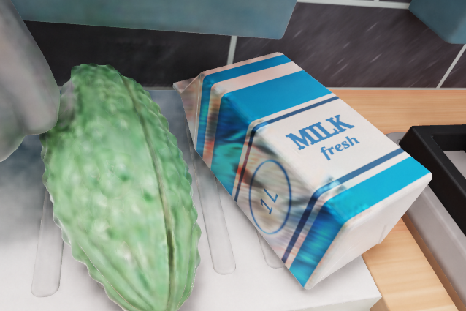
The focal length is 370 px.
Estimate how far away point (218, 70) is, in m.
0.13
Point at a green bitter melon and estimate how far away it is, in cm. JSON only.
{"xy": [123, 222], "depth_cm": 9.0}
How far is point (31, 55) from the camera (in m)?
0.09
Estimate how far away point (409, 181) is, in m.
0.10
